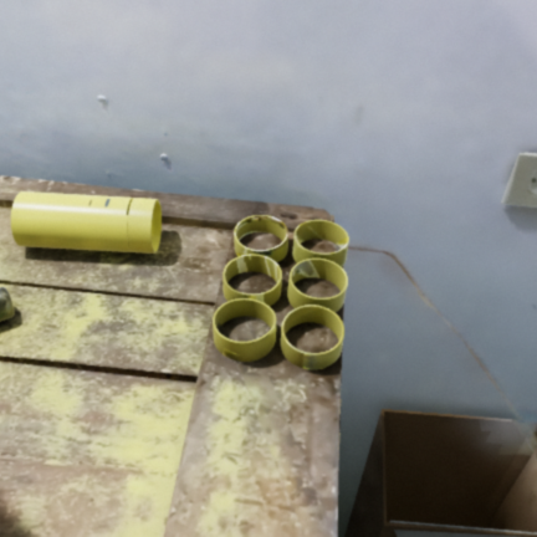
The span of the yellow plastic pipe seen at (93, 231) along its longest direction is 10.4 centimeters.
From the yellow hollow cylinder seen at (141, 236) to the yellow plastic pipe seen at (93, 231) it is 4.2 centimeters.
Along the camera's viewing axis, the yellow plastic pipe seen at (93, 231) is 55.5 centimeters out.
